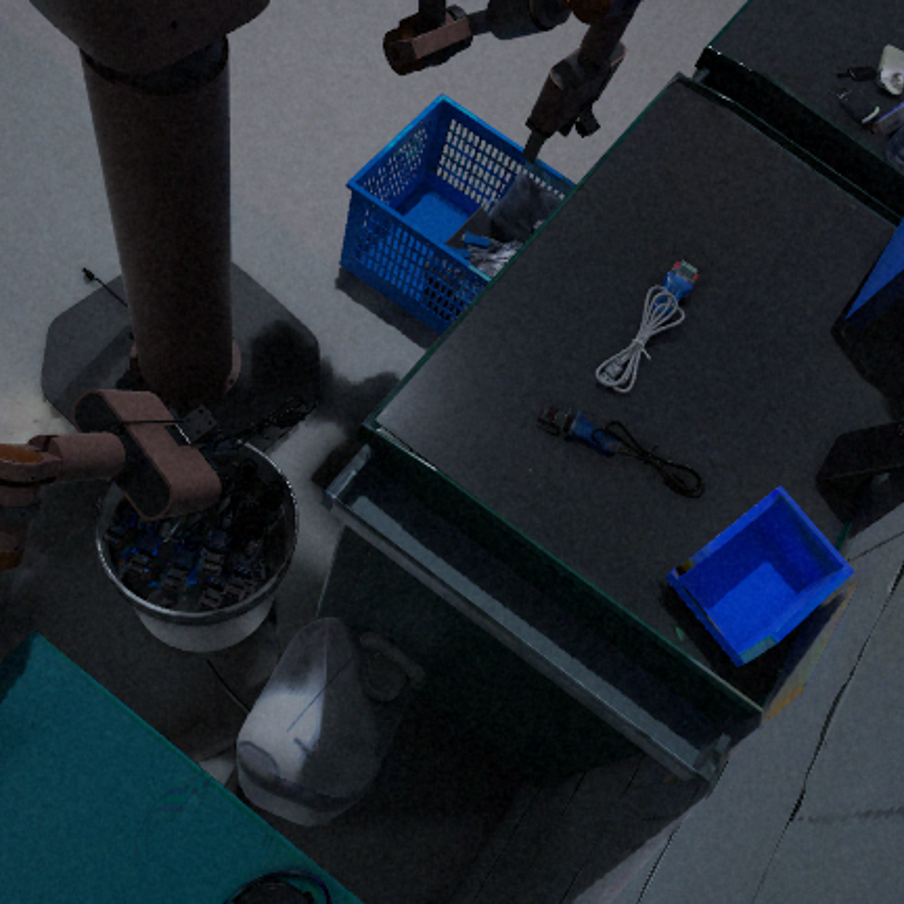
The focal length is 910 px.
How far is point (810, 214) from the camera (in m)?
1.16
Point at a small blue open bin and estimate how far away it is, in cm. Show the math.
Position in the image: (764, 591)
Opposite edges: (703, 623), (819, 529)
Size in the image = sqrt((819 - 703)**2 + (623 - 529)**2) = 149 px
Real size ~ 14.8 cm
Distance = focal length * real size / size in the image = 910 * 14.8 / 149 = 90.4 cm
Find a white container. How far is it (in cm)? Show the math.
Position in the image: (344, 697)
Opposite edges: (263, 689), (384, 753)
Size in the image = sqrt((384 - 263)**2 + (753 - 689)**2) = 137 px
Real size ~ 18.6 cm
Distance = focal length * real size / size in the image = 910 * 18.6 / 137 = 123.5 cm
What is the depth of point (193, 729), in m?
1.55
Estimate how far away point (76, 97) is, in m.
2.04
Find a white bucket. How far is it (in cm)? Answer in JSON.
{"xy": [185, 628], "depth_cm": 140.8}
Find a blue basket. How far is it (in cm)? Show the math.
Position in the image: (407, 222)
Opposite edges: (369, 286), (504, 136)
Size in the image = sqrt((504 - 369)**2 + (286 - 136)**2) = 202 px
Real size ~ 43.1 cm
Distance = focal length * real size / size in the image = 910 * 43.1 / 202 = 194.2 cm
